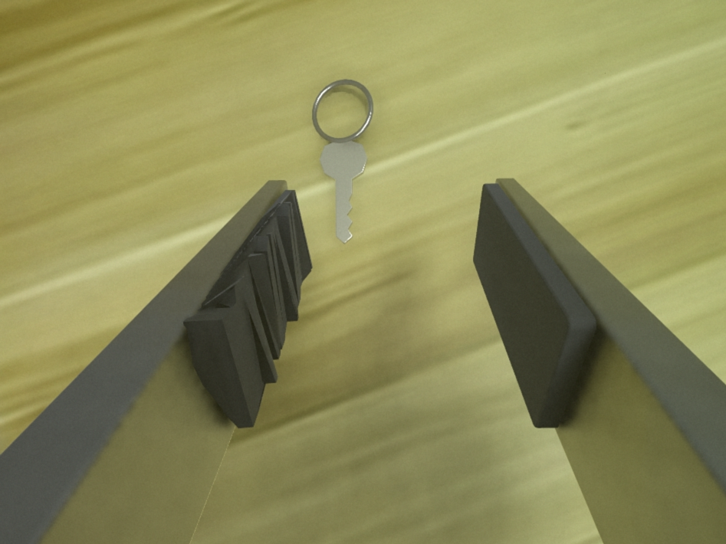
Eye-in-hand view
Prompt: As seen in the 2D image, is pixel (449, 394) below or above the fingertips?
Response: Below.

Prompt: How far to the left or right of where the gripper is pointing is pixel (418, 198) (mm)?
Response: 11 millimeters to the right.

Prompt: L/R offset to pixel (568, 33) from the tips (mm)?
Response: 79 millimeters to the right.

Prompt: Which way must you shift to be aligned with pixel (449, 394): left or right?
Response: Right.

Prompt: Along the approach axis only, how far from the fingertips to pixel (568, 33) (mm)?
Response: 123 millimeters.

